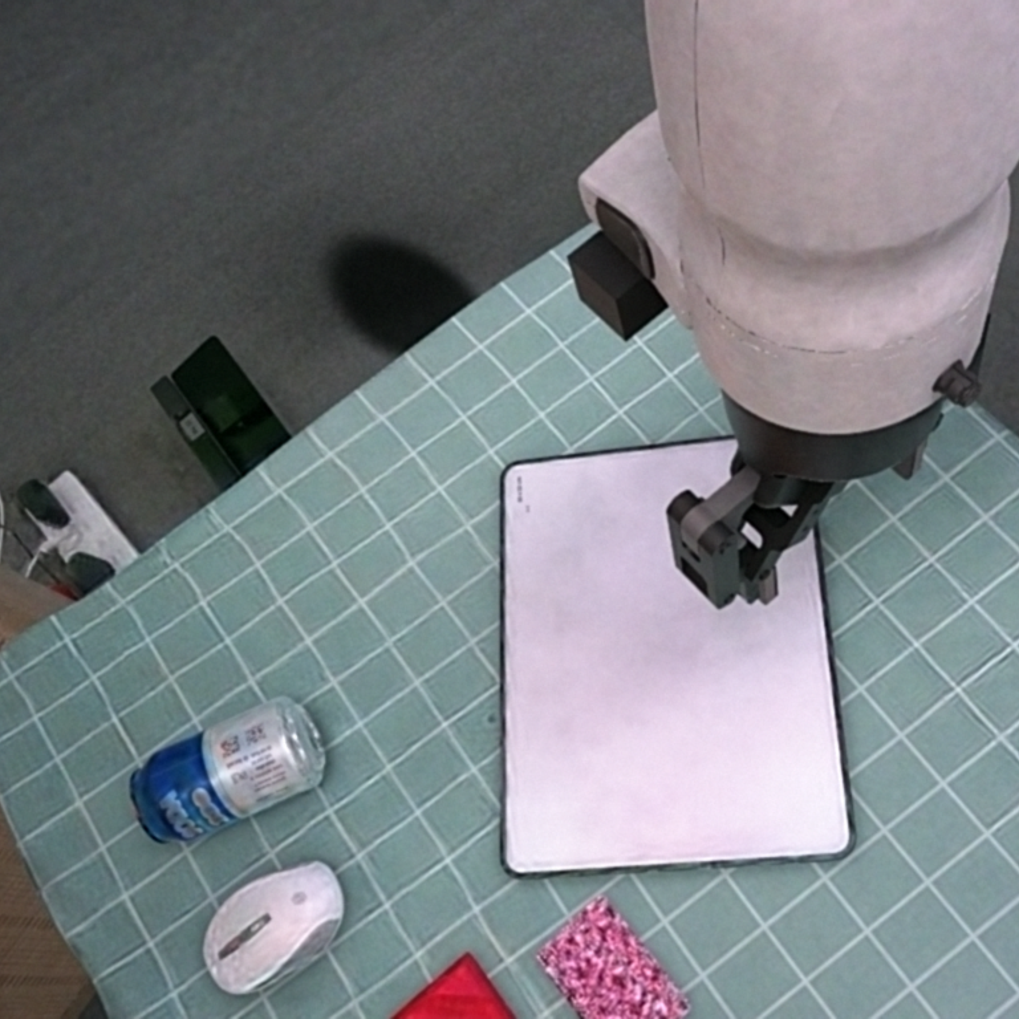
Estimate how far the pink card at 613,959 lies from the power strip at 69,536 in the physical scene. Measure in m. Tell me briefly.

Straight line: 1.349 metres.

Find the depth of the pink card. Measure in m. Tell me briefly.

The pink card sits about 0.722 metres away.

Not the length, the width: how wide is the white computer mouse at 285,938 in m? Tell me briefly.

0.064 metres

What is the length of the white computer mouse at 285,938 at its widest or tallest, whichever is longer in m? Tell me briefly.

Around 0.096 metres long.

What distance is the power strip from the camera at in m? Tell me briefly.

1.774 metres.

